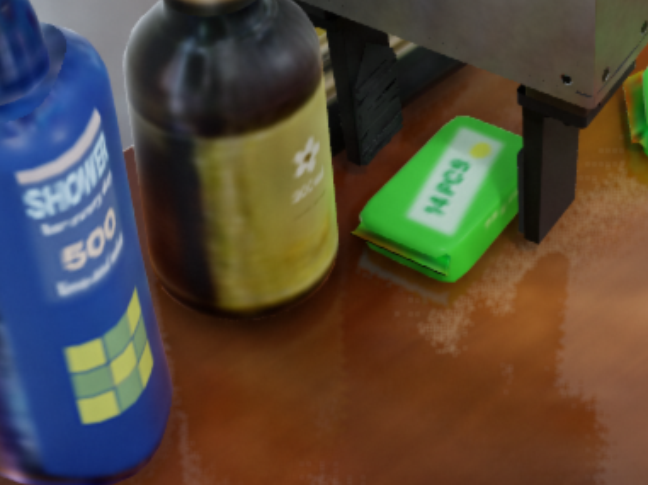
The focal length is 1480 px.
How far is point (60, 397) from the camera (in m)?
0.50
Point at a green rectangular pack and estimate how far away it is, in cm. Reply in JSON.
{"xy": [419, 208], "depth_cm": 60.2}
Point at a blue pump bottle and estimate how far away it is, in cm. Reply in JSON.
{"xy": [77, 312], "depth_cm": 47.8}
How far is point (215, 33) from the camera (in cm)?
51.7
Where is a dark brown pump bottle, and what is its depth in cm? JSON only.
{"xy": [227, 220], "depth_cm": 54.9}
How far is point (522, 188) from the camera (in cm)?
56.8
